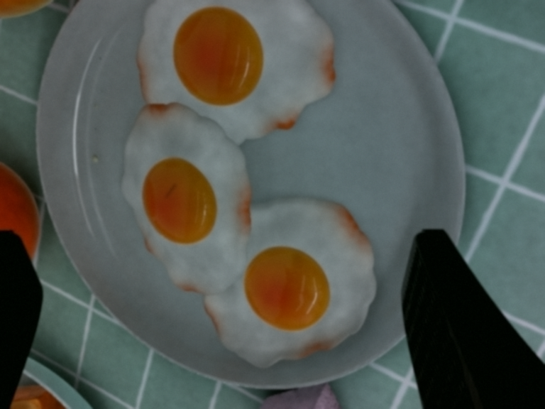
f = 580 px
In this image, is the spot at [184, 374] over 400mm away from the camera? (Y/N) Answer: N
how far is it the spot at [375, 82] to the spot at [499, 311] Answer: about 132mm
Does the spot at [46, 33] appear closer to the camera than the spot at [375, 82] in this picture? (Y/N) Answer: N
